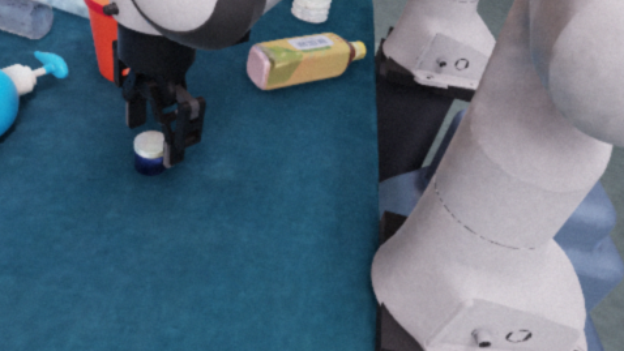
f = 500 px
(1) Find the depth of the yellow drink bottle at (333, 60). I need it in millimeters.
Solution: 800 millimetres from the camera.
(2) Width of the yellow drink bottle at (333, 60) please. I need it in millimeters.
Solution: That'd be about 70 millimetres.
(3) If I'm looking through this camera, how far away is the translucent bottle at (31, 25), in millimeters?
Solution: Around 712 millimetres.
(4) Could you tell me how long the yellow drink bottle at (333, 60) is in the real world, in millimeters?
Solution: Approximately 183 millimetres.
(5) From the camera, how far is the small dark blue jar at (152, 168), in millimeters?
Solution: 573 millimetres.
